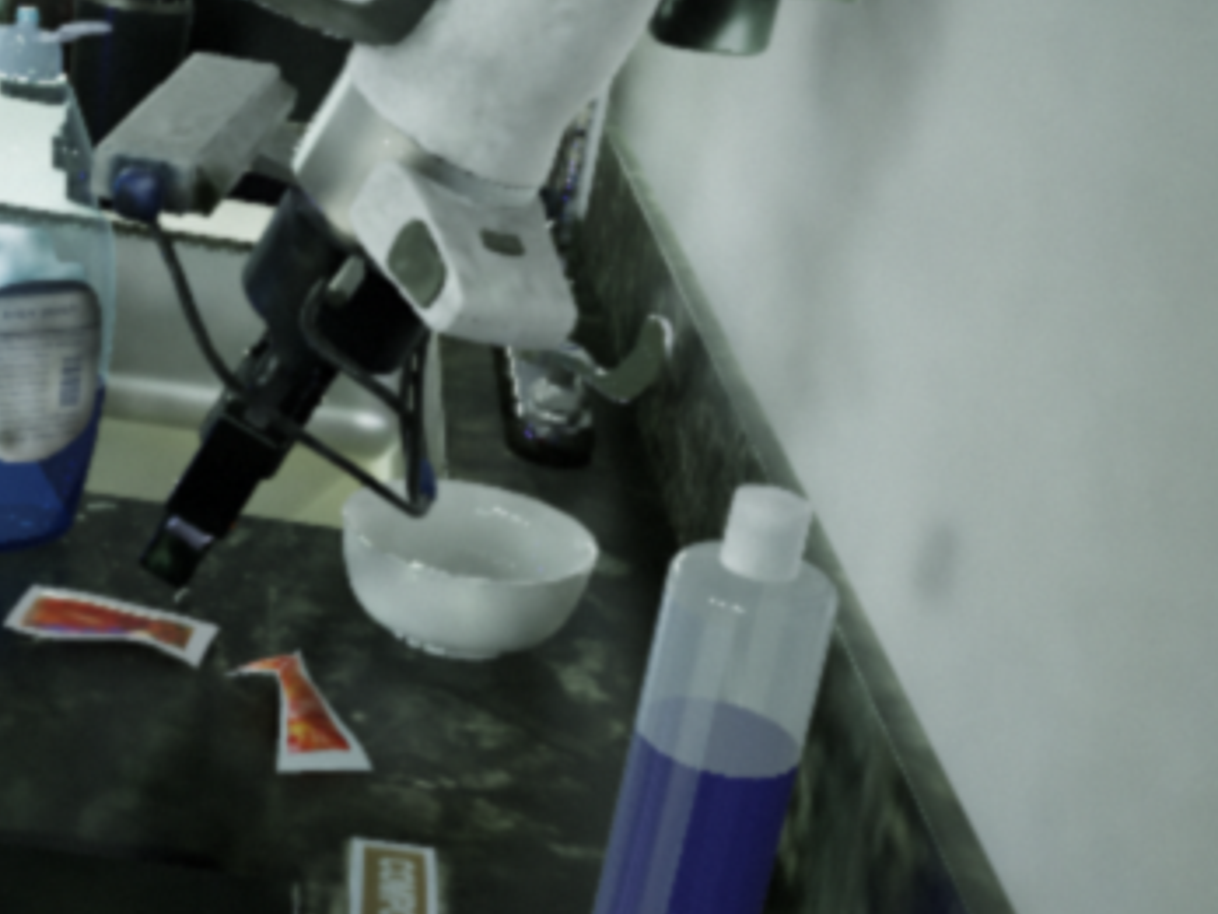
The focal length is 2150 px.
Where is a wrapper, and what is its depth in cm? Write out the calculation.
Location: (187, 646)
Edges: (16, 605), (209, 641)
Size in the image = √((209 − 16)² + (641 − 605)²) = 196 px
True size ≈ 8.5 cm
Distance from the camera = focal length × true size / size in the image = 2150 × 8.5 / 196 = 93.2 cm
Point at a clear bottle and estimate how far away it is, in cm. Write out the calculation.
Location: (750, 726)
Edges: (626, 749), (794, 786)
Size in the image = √((794 − 626)² + (786 − 749)²) = 172 px
True size ≈ 5.7 cm
Distance from the camera = focal length × true size / size in the image = 2150 × 5.7 / 172 = 71.2 cm
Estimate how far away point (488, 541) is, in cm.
103.4
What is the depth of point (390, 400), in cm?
76.2
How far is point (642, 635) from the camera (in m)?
1.031
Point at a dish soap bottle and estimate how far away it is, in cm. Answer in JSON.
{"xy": [1, 442], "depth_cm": 96.8}
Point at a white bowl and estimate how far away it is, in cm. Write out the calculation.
Location: (470, 600)
Edges: (346, 569), (590, 569)
Size in the image = 590 − 346 = 244 px
True size ≈ 10.9 cm
Distance from the camera = focal length × true size / size in the image = 2150 × 10.9 / 244 = 96.0 cm
